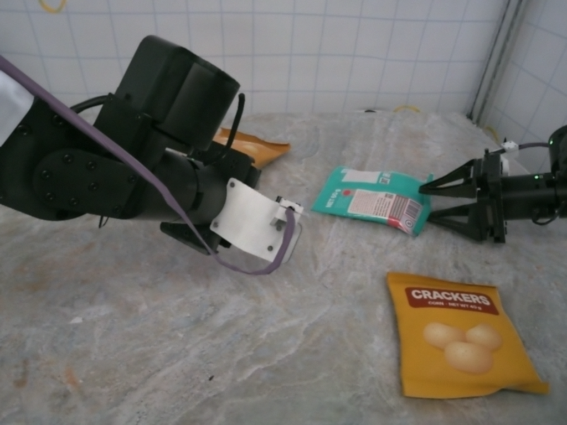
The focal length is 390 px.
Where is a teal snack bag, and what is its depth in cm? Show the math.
Location: (362, 188)
Edges: (327, 180), (431, 207)
Span in pixels = sqrt((431 - 327)^2 + (207 - 180)^2) = 107 px
Real span: about 16.4 cm
Distance from the camera = focal length * real span / span in pixels = 390 * 16.4 / 107 = 59.8 cm
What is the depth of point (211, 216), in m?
0.35
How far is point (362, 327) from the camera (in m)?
0.42
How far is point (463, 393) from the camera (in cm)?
34.9
